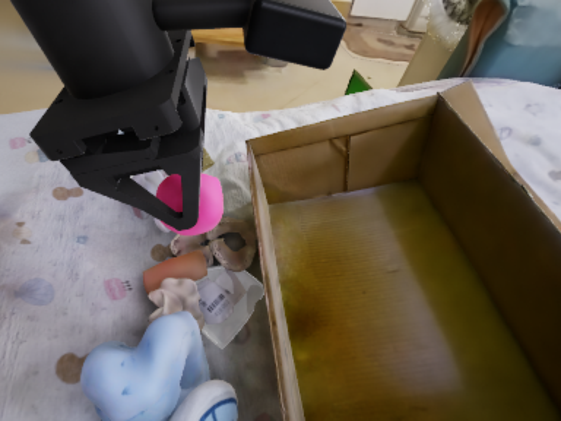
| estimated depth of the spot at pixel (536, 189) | 53.6cm |
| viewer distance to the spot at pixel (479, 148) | 28.1cm |
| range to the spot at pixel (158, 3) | 14.6cm |
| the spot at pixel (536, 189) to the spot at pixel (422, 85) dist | 23.5cm |
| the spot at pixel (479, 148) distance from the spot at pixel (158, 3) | 25.0cm |
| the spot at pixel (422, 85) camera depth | 61.2cm |
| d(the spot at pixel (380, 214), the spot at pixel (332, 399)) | 19.0cm |
